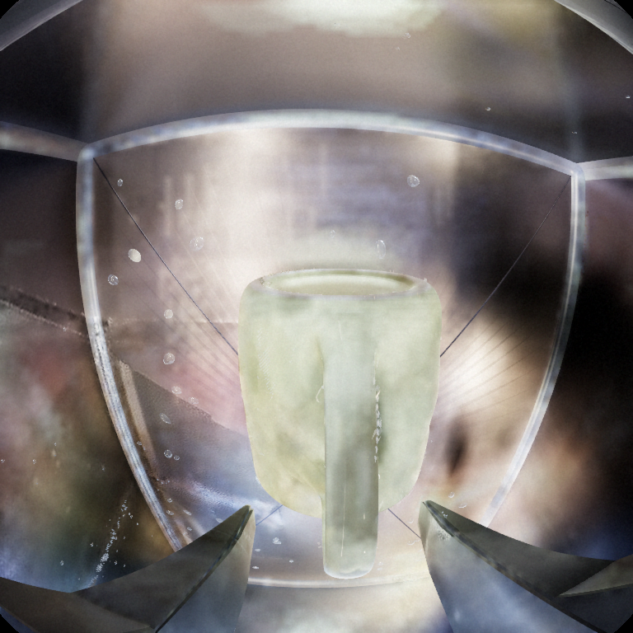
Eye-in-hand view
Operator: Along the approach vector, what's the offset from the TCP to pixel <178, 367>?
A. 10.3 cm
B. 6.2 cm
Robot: A. 10.3 cm
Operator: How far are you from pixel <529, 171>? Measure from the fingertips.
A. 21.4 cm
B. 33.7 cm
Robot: A. 21.4 cm
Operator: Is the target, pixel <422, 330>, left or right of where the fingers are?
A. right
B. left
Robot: A. right
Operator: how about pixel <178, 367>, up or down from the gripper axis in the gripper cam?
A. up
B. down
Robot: A. up
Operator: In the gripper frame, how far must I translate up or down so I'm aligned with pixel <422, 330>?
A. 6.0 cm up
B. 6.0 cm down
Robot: A. 6.0 cm up
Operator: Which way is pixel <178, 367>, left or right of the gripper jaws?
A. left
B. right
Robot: A. left
